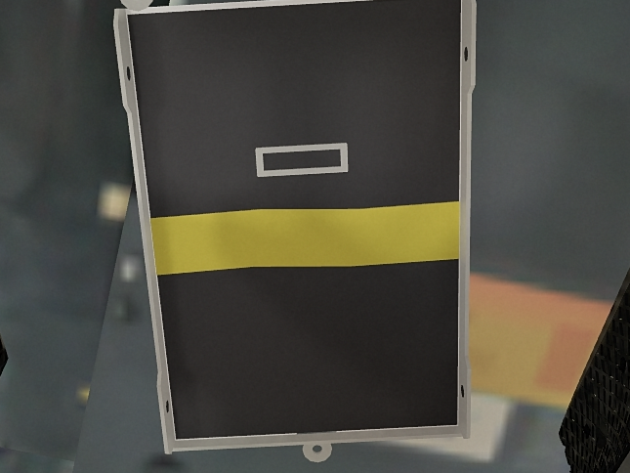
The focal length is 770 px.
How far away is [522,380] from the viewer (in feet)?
0.62

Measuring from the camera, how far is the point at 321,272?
0.584ft

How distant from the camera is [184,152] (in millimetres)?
169

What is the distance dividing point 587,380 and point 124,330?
107 mm

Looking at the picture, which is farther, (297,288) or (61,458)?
(61,458)

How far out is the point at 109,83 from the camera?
0.582ft

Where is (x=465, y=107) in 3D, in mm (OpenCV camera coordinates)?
(32, -28, 164)

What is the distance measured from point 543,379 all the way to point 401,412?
1.40 inches

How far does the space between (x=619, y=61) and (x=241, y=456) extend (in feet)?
0.42

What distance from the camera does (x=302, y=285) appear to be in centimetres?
17.9

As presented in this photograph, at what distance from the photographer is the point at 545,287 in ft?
0.60

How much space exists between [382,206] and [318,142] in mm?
21

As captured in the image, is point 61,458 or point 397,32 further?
point 61,458

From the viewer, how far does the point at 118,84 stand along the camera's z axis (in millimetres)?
178

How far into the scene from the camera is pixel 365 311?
0.18 metres

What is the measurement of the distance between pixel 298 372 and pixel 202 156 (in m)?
0.06

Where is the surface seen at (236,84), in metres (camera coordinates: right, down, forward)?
(-0.017, -0.033, 0.165)

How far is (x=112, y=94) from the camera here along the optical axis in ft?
0.58

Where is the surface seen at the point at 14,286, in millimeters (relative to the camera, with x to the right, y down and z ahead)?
(-76, 13, 190)

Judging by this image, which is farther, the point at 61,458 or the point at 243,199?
the point at 61,458

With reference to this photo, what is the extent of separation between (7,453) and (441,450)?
0.11m
